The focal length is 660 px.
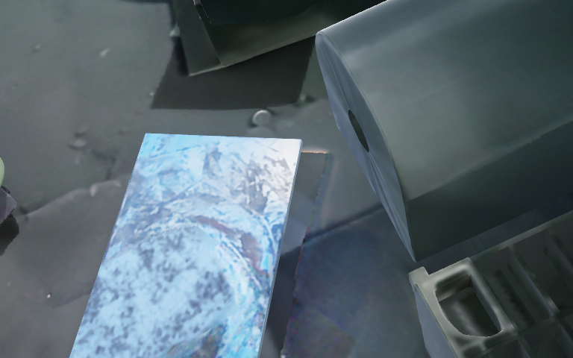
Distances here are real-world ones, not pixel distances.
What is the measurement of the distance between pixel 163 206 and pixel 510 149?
0.43m

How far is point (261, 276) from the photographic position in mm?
676

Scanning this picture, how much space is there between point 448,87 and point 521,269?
0.17 metres

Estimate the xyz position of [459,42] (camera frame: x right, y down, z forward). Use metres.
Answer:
(0.109, -0.086, 0.414)

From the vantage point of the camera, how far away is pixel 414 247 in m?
0.48

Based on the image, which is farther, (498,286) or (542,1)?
(498,286)

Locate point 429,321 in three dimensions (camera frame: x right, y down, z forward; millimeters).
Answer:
(114, 114, 523)

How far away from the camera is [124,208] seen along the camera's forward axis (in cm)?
75.9

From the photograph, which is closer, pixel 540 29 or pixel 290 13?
pixel 540 29

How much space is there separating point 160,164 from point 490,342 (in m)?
0.45

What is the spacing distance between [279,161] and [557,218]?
1.053 feet

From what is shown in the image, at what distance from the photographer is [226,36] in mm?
879

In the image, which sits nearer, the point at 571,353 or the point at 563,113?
the point at 563,113

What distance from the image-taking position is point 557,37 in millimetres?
412

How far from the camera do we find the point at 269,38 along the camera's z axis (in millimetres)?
900

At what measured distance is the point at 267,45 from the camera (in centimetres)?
90.9

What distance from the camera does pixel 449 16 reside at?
1.387 ft

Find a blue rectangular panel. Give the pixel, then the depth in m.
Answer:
(204, 249), 0.708 m
